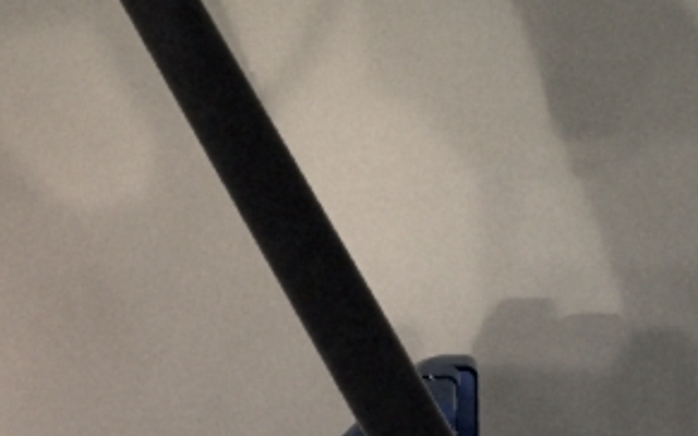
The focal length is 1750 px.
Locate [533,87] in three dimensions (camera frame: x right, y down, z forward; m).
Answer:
(0.025, -0.018, 0.237)

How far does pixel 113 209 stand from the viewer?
0.249 metres

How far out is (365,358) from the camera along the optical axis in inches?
3.71

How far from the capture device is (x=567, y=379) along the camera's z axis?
0.252 meters

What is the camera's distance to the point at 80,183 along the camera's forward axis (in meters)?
0.248

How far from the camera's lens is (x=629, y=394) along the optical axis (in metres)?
0.252

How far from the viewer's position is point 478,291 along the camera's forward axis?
9.78 inches

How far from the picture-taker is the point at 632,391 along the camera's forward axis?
252 millimetres

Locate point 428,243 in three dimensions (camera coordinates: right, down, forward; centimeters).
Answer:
(1.1, 0.4, 24.7)

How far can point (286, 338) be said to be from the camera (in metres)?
0.254

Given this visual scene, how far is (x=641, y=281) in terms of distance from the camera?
0.807 feet
